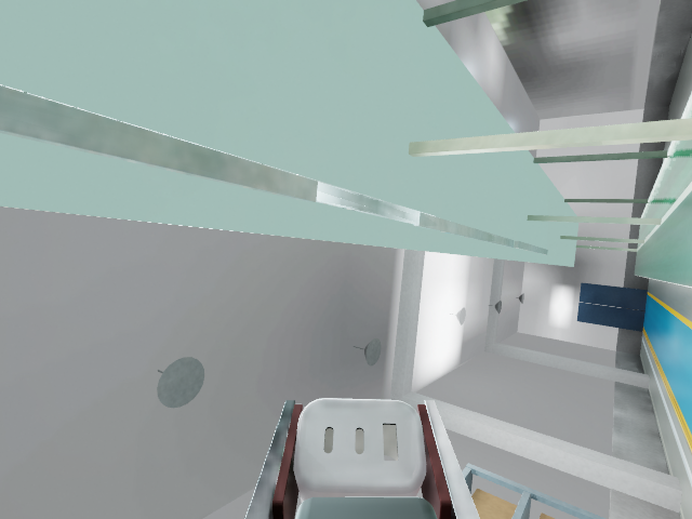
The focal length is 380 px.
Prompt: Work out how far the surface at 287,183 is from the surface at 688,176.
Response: A string stretched from the surface at 287,183 to the surface at 688,176 would measure 1.69 m.

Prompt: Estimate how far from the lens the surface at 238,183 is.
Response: From the lens, the surface at 238,183 is about 0.70 m away.

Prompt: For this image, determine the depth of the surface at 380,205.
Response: In this image, the depth of the surface at 380,205 is roughly 1.13 m.

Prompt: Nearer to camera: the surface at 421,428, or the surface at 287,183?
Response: Comparing the surface at 421,428 and the surface at 287,183, the smaller distance from the camera belongs to the surface at 421,428.

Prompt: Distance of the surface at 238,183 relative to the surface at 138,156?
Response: Straight-line distance, the surface at 138,156 to the surface at 238,183: 0.18 m.

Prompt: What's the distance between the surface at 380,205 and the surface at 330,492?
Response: A string stretched from the surface at 380,205 to the surface at 330,492 would measure 1.04 m.

